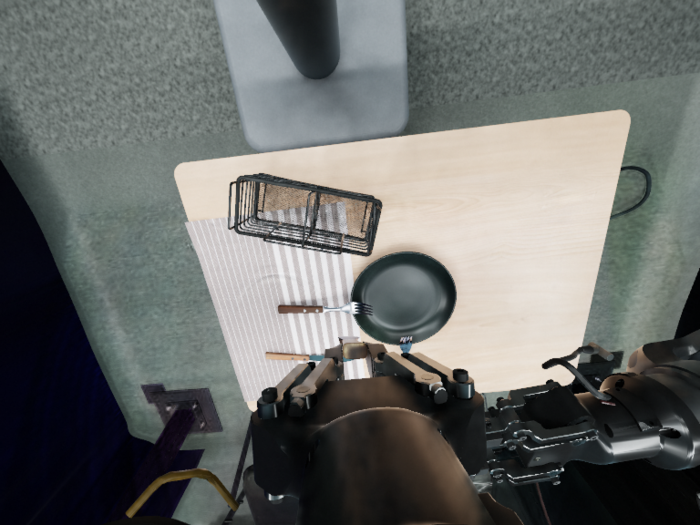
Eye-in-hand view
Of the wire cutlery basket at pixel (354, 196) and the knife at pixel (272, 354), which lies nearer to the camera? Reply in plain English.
Between the wire cutlery basket at pixel (354, 196) and the knife at pixel (272, 354), the one more in the foreground is the wire cutlery basket.

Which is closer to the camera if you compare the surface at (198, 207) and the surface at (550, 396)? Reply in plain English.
Between the surface at (198, 207) and the surface at (550, 396), the one more in the foreground is the surface at (550, 396).

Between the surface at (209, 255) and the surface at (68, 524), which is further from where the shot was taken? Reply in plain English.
In this photo, of the surface at (68, 524) and the surface at (209, 255), the more distant one is the surface at (68, 524).

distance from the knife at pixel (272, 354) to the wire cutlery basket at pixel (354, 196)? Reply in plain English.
The knife at pixel (272, 354) and the wire cutlery basket at pixel (354, 196) are 421 mm apart.

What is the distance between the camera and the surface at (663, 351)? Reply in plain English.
As far as I can tell, the surface at (663, 351) is 260 mm from the camera.

